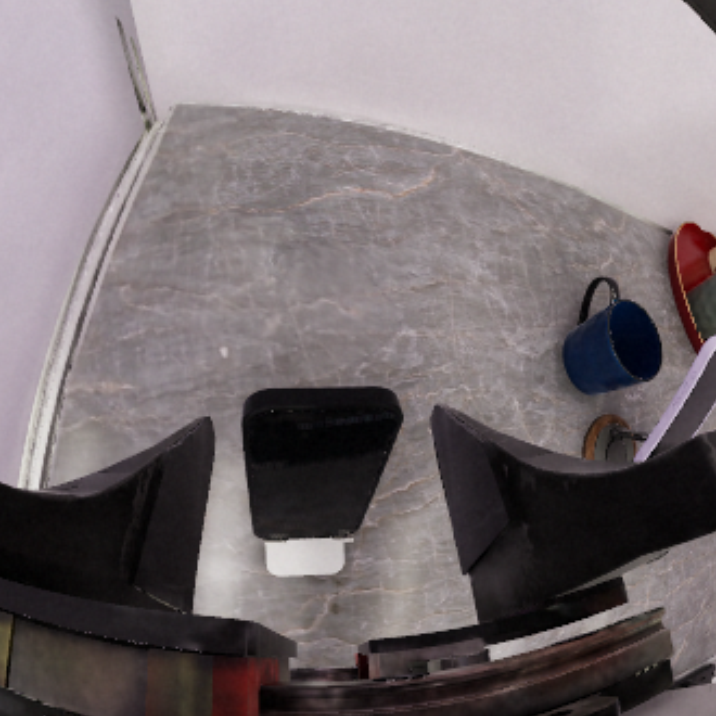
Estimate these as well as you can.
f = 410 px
Question: In this image, how far are the gripper's fingertips from the white phone stand near (322, 552)?
(A) 8.3 cm
(B) 22.8 cm
(C) 16.3 cm
(D) 11.6 cm
Answer: B

Question: What is the fingertip distance to the dark blue mug near (595, 367)?
(A) 61.2 cm
(B) 10.9 cm
(C) 19.4 cm
(D) 34.5 cm
Answer: D

Question: Find the distance between the black phone near (298, 450) and the camera.
(A) 19.7 cm
(B) 5.4 cm
(C) 10.3 cm
Answer: A

Question: Are the gripper fingertips closer than 50 cm to the phone near (673, 430)?
(A) No
(B) Yes
Answer: B

Question: hmm, pixel (341, 461)... left of my hand or right?
(A) left
(B) right
Answer: B

Question: I want to know the distance between the gripper fingertips and pixel (220, 372).
(A) 5.7 cm
(B) 2.8 cm
(C) 11.6 cm
(D) 23.5 cm
Answer: D

Question: Pixel (424, 200): left or right of the hand?
(A) left
(B) right
Answer: B

